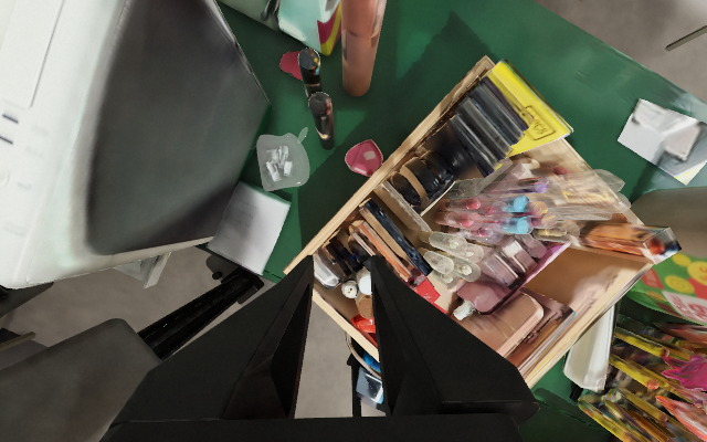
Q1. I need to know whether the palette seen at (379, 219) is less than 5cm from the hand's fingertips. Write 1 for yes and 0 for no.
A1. 0

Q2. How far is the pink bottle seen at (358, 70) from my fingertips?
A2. 21.4cm

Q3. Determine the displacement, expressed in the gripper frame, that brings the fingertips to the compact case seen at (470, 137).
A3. right 10.1cm, up 4.8cm, forward 9.0cm

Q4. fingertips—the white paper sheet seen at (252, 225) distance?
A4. 21.0cm

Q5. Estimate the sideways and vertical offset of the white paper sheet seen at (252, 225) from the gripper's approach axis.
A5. left 12.3cm, down 7.2cm

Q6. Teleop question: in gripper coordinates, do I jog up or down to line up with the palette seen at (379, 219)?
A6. down

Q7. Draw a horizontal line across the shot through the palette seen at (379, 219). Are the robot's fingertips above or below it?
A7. below

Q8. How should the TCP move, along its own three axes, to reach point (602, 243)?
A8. right 24.4cm, down 4.4cm, forward 6.8cm

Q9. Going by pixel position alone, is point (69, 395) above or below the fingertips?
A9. below

